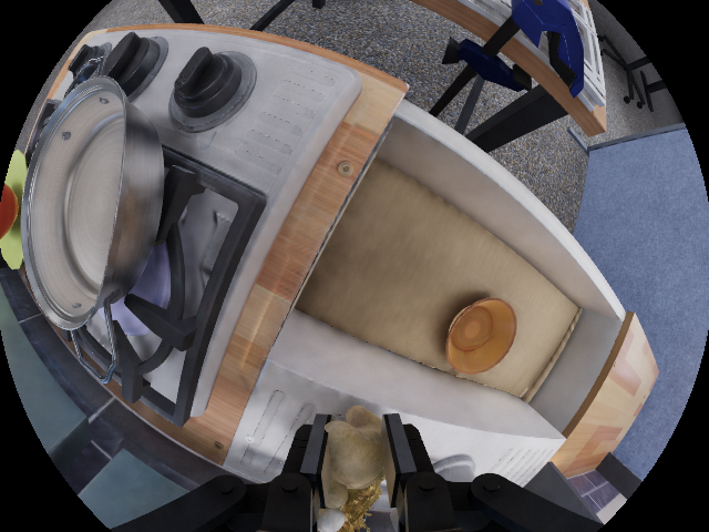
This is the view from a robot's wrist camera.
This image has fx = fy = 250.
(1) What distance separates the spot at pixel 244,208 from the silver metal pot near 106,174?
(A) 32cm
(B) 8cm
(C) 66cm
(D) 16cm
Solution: B
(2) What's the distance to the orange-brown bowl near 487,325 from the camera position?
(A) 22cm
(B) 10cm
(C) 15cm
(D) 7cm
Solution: A
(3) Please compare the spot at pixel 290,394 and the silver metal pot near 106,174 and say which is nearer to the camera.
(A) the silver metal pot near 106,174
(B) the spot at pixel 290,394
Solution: A
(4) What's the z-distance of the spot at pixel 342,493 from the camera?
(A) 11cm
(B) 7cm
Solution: B
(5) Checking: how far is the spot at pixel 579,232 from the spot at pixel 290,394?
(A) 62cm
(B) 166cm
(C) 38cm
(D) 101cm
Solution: D
